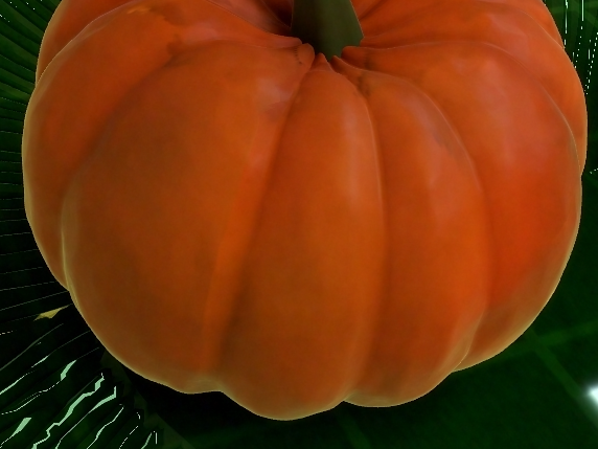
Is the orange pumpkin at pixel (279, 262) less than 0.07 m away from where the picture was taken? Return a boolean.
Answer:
false
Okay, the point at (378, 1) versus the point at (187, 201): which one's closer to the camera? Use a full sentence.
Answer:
Of the point at (378, 1) and the point at (187, 201), nearest the camera position is the point at (187, 201).
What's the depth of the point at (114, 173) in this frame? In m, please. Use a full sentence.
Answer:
Relative to the camera, the point at (114, 173) sits at a depth of 0.137 m.
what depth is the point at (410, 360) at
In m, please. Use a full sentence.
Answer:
The distance between the camera and the point at (410, 360) comes out to 0.145 m.
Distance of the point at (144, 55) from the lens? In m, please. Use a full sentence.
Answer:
The estimated depth of the point at (144, 55) from the camera is 0.140 m.
